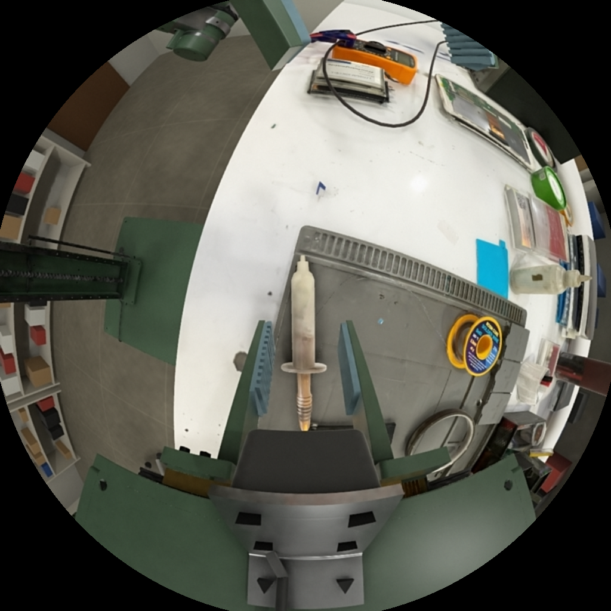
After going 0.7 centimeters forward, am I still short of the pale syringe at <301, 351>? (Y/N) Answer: Y
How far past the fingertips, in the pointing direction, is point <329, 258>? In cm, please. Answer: 6.9 centimeters
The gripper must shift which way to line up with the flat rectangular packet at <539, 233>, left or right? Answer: Right
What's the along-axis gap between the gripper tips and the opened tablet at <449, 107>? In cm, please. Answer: 16.7 centimeters
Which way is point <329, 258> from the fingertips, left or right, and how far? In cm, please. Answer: Right: 1.9 centimeters
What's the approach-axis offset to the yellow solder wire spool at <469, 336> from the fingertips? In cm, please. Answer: 1.3 centimeters
